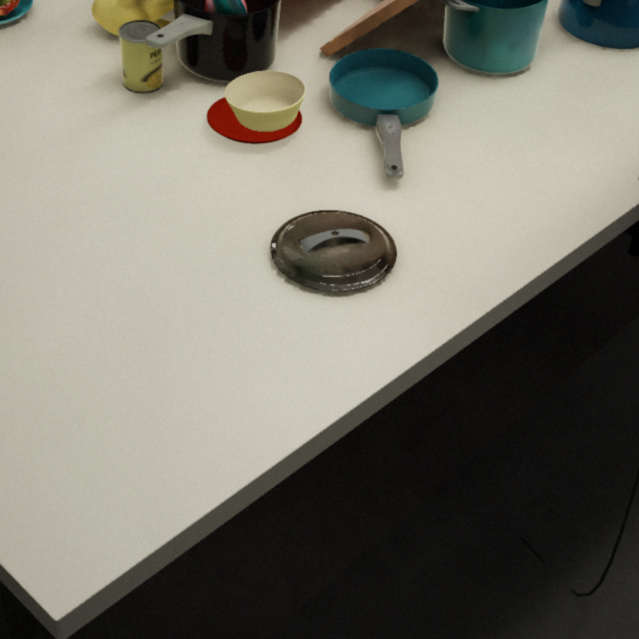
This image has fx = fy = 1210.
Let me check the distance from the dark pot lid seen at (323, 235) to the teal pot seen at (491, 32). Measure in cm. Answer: 36.5cm.
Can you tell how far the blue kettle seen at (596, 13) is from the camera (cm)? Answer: 136.8cm.
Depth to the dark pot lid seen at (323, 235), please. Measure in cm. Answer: 107.4cm.
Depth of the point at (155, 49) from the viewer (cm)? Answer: 124.8cm.
